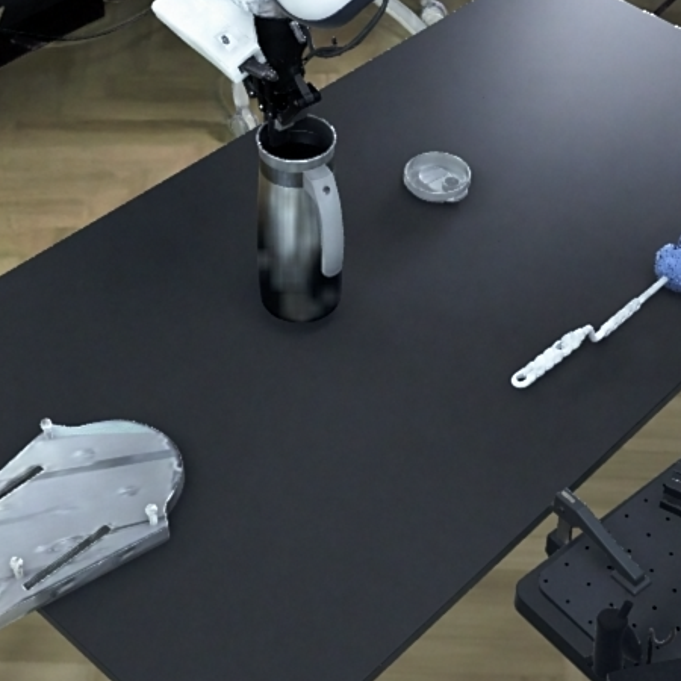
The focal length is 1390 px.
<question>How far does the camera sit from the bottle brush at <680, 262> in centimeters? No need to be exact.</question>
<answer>161 cm.</answer>
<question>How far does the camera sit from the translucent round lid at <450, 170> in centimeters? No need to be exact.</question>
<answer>181 cm.</answer>
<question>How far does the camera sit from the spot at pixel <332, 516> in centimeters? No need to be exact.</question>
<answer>142 cm.</answer>
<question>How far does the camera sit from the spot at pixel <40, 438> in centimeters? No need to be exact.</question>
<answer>147 cm.</answer>
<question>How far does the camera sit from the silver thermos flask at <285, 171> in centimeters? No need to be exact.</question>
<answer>143 cm.</answer>
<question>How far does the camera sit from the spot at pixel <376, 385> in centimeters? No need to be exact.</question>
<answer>155 cm.</answer>
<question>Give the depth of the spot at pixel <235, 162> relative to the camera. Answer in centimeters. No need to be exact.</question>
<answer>183 cm.</answer>
